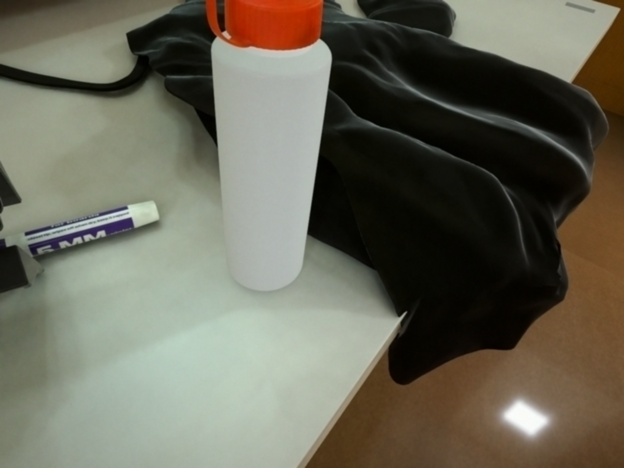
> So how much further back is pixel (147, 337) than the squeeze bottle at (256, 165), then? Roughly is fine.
That's about 2 inches.
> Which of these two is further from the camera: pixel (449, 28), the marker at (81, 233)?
Pixel (449, 28).
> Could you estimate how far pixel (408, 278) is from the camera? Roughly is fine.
Its depth is about 12 inches.
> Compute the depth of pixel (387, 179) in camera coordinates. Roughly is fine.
I'd say 11 inches.
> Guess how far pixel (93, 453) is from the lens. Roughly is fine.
It's roughly 8 inches from the lens.
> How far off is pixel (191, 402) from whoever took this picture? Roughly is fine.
About 9 inches from the camera.
